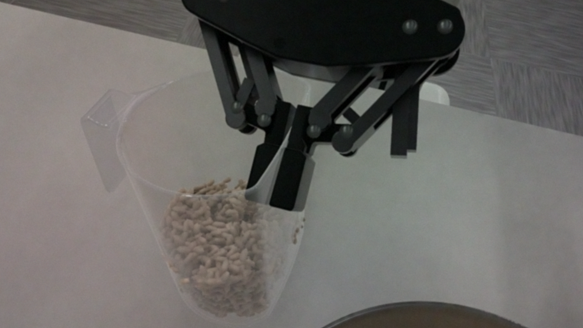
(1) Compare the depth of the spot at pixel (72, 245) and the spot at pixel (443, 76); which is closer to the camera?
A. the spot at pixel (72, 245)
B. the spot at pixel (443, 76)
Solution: A.
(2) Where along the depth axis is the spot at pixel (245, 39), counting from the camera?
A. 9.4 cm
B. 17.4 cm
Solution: B.
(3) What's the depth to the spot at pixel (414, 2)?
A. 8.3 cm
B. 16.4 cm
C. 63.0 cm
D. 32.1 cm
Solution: B.
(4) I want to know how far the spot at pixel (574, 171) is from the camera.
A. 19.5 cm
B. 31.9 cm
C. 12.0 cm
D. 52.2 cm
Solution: D.
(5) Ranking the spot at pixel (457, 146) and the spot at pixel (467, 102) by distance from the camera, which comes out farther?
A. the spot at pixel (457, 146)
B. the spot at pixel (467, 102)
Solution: B.
